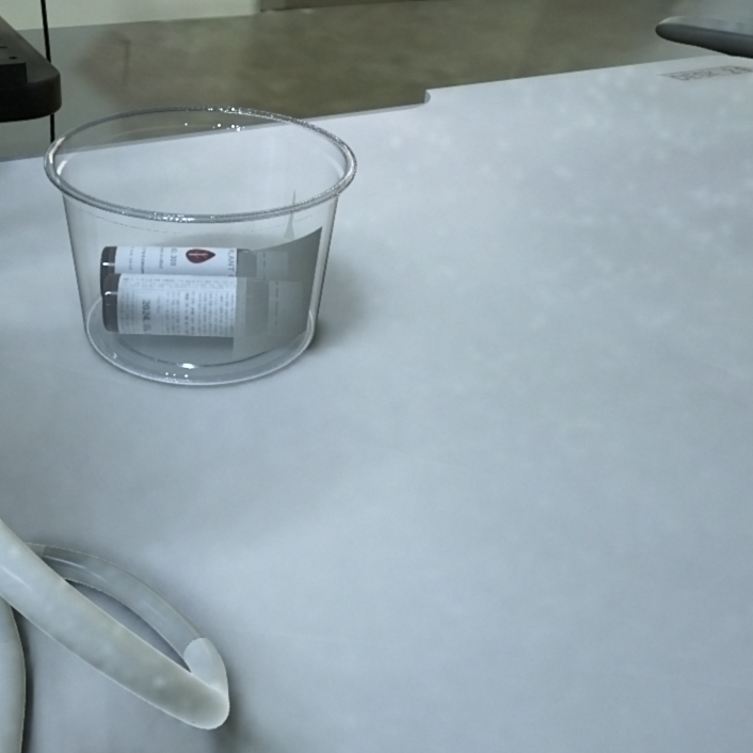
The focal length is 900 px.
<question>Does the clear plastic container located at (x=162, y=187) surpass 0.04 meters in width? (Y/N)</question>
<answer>Y</answer>
